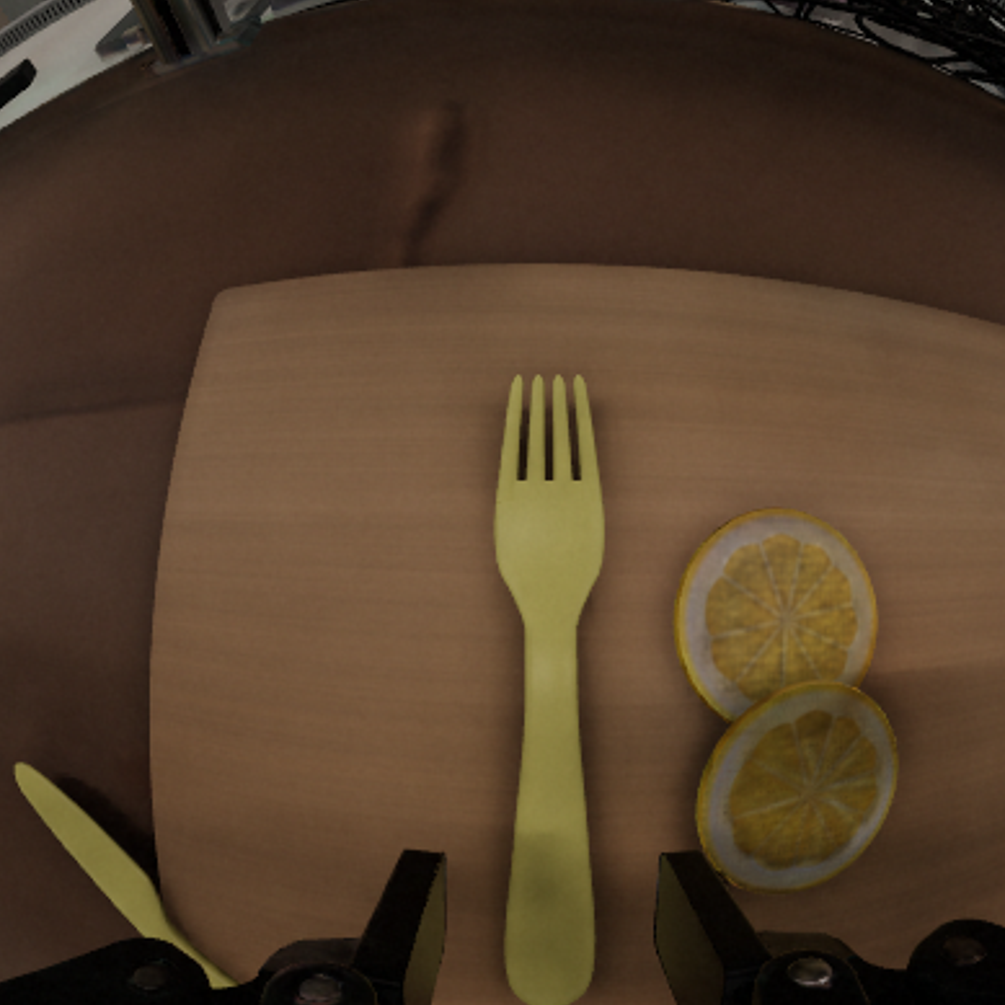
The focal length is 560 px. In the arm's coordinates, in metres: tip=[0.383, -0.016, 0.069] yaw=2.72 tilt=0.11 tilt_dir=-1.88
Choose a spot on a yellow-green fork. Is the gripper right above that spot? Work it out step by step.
Yellow-green fork: at (554, 871)
Where the gripper would land: (553, 845)
Offset right in the picture: about 0.000 m
Offset up in the picture: about -0.008 m
Picture right, in the arm's axes = (cos(yaw), sin(yaw)) = (cos(2.72), sin(2.72)) = (-0.912, 0.409)
Picture up, in the arm's axes = (-sin(yaw), cos(yaw)) = (-0.409, -0.912)
Move = offset right * picture right + offset up * picture up = 0.000 * (-0.912, 0.409) + (-0.008) * (-0.409, -0.912) = (0.003, 0.007) m
New position = tip + move = (0.383, -0.016) + (0.003, 0.007) = (0.386, -0.009) m
Distance to move = sqrt(0.003^2 + 0.007^2) = 0.008 m
Lined up (within 0.02 m)? 0.008 < 0.02, so yes
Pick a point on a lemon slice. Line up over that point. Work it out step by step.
Lemon slice: at (776, 611)
Where the gripper would land: (553, 845)
Offset right in the picture: about 0.057 m
Offset up in the picture: about 0.055 m
Picture right, in the arm's axes = (cos(yaw), sin(yaw)) = (cos(2.72), sin(2.72)) = (-0.912, 0.409)
Picture up, in the arm's axes = (-sin(yaw), cos(yaw)) = (-0.409, -0.912)
Move = offset right * picture right + offset up * picture up = 0.057 * (-0.912, 0.409) + 0.055 * (-0.409, -0.912) = (-0.074, -0.027) m
New position = tip + move = (0.383, -0.016) + (-0.074, -0.027) = (0.309, -0.043) m
Distance to move = sqrt((-0.074)^2 + (-0.027)^2) = 0.079 m
Lined up before the move (within 0.02 m)? 0.079 >= 0.02, so no
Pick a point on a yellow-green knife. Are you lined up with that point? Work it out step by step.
Yellow-green knife: at (107, 861)
Where the gripper would land: (553, 845)
Offset right in the picture: about -0.136 m
Offset up in the picture: about -0.029 m
Picture right, in the arm's axes = (cos(yaw), sin(yaw)) = (cos(2.72), sin(2.72)) = (-0.912, 0.409)
Picture up, in the arm's axes = (-sin(yaw), cos(yaw)) = (-0.409, -0.912)
Move = offset right * picture right + offset up * picture up = -0.136 * (-0.912, 0.409) + (-0.029) * (-0.409, -0.912) = (0.136, -0.029) m
New position = tip + move = (0.383, -0.016) + (0.136, -0.029) = (0.519, -0.045) m
Distance to move = sqrt(0.136^2 + (-0.029)^2) = 0.139 m
Lined up (within 0.02 m)? 0.139 >= 0.02, so no
